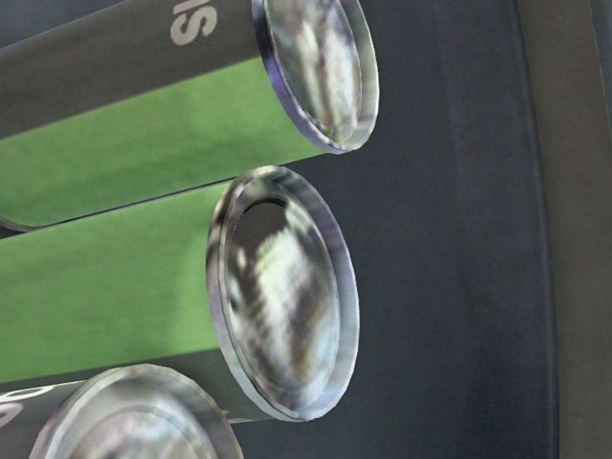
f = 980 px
The distance from the camera to the small can located at <85, 86> is twenty-three centimetres.
Seen from the camera, the spot at pixel <202, 336> lies at a depth of eighteen centimetres.
The spot at pixel <201, 179> is at a depth of twenty-four centimetres.
Of the spot at pixel <81, 303> and the spot at pixel <96, 37>, the one farther from the camera is the spot at pixel <96, 37>.
From the viewpoint of this photo, the spot at pixel <311, 284> is twenty-one centimetres away.
Judging by eye, the spot at pixel <475, 8> is thirty-one centimetres from the camera.
A straight line from the spot at pixel <131, 247> to the small can located at <85, 86> would be six centimetres long.
The spot at pixel <131, 247> lies at roughly nineteen centimetres from the camera.
